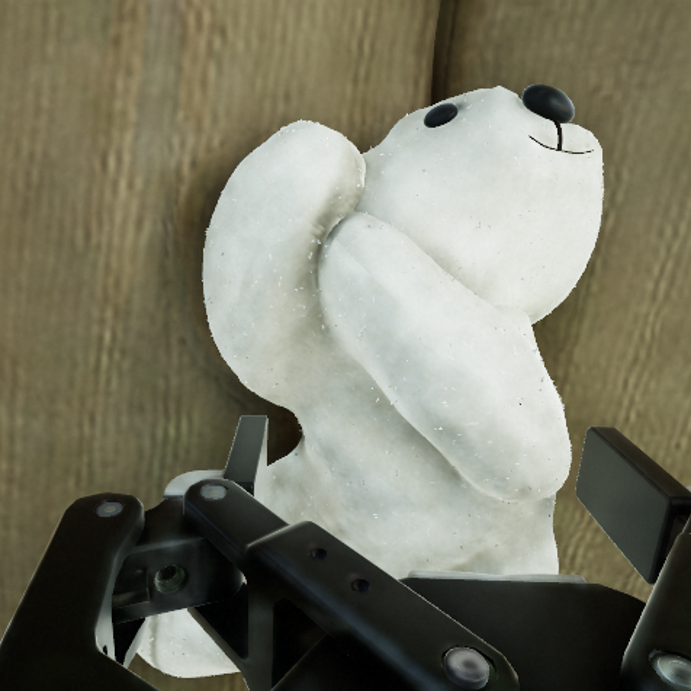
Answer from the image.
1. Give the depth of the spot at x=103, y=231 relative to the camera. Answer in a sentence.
As far as I can tell, the spot at x=103, y=231 is 16.9 cm from the camera.
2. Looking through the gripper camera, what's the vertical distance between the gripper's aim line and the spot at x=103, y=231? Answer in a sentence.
In the gripper frame, the vertical correction needed to align with the spot at x=103, y=231 is 5.7 cm up.
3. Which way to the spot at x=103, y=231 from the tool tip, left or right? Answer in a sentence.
Relative to the end effector, the spot at x=103, y=231 falls on the left.
